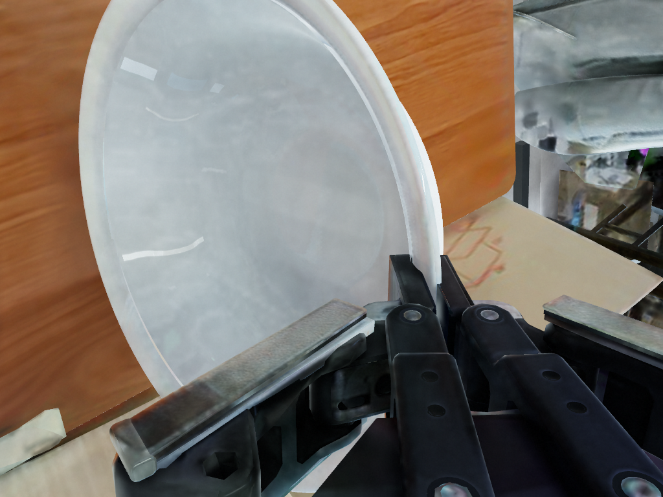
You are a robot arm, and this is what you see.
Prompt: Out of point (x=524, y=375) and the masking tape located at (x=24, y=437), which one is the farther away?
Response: masking tape located at (x=24, y=437)

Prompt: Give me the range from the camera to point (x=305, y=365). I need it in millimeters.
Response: 106

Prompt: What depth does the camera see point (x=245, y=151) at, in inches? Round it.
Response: 11

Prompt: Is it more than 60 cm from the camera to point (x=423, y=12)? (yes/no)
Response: no

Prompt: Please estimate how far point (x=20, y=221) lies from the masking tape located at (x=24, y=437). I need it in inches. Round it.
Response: 6

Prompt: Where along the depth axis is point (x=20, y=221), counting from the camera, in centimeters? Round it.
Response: 33

